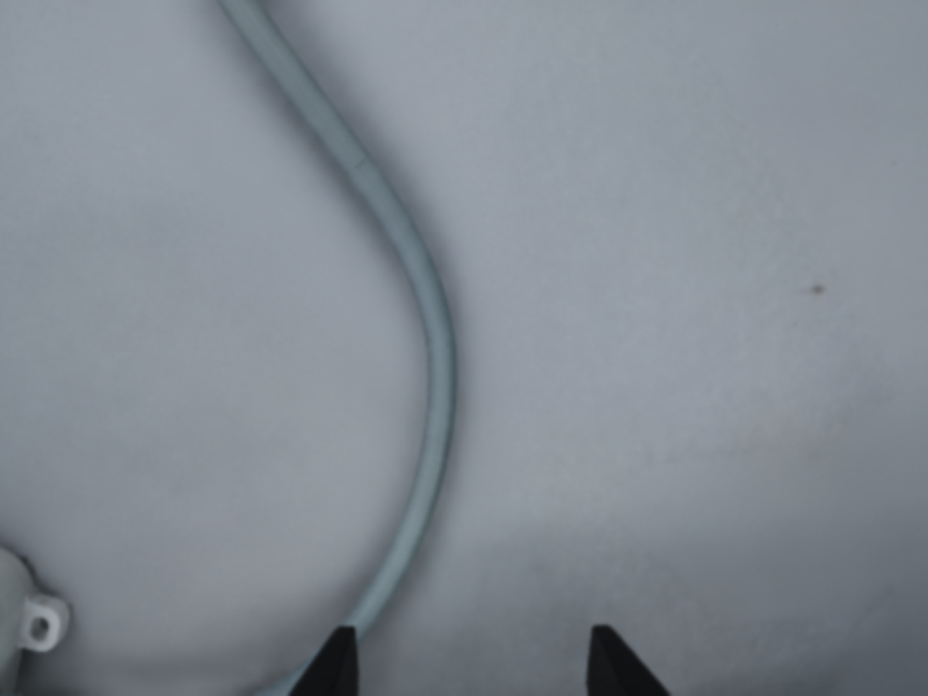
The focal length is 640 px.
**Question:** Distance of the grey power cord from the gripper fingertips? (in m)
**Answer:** 0.058

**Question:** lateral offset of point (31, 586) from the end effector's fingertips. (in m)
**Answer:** 0.110 left

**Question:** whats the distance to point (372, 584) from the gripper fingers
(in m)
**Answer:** 0.048

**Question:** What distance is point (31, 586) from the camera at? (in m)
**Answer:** 0.161

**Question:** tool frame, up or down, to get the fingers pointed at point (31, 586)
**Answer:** down

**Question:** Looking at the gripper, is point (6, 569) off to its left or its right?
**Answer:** left

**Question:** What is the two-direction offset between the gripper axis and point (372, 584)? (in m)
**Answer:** 0.023 left; 0.020 down

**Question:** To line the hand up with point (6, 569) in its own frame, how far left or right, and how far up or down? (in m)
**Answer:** 0.112 left; 0.018 down

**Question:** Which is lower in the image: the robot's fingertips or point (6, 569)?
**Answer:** the robot's fingertips

